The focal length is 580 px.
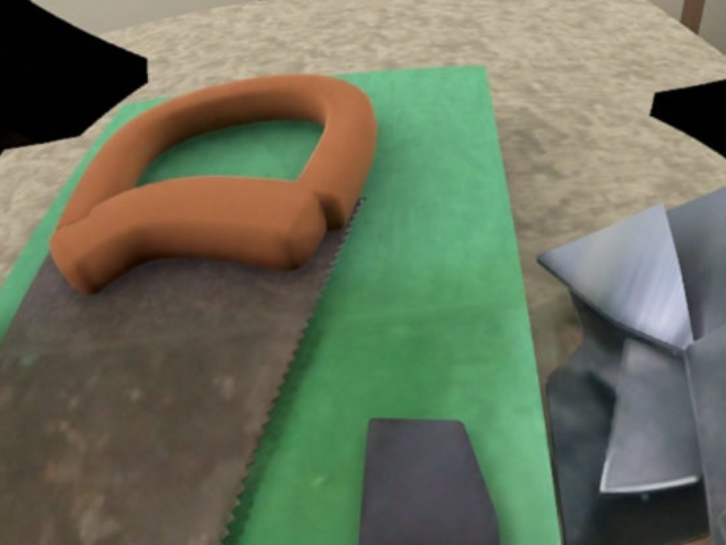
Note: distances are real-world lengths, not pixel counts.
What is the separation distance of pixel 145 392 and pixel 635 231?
0.17 m

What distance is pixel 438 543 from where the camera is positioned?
140mm

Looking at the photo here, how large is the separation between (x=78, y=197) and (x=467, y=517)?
208 mm

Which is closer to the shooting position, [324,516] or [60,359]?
[324,516]

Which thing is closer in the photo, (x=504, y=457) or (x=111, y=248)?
(x=504, y=457)

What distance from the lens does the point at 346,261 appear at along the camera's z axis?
0.22 metres

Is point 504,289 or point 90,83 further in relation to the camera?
point 504,289

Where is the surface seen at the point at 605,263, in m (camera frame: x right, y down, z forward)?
(0.089, -0.004, 0.202)

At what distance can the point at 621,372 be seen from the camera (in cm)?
18.4

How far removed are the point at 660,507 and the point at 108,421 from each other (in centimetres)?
17.4

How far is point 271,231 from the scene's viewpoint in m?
0.21

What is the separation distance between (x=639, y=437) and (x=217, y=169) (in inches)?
8.80

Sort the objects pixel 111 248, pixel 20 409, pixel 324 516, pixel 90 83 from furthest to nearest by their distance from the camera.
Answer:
pixel 111 248 → pixel 20 409 → pixel 324 516 → pixel 90 83

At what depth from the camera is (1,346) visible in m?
0.20

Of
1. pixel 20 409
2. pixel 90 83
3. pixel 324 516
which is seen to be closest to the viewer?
pixel 90 83

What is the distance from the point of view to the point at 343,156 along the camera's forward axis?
238 millimetres

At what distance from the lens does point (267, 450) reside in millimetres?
169

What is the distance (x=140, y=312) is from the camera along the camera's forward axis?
0.21 m

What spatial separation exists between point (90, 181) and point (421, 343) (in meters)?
0.17

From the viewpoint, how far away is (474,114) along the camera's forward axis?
297 mm

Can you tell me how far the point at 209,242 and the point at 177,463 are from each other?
0.09 metres

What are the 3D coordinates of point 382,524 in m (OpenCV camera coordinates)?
(0.004, 0.067, 0.146)

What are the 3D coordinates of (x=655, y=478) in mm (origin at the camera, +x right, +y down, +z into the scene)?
(84, 61, 147)
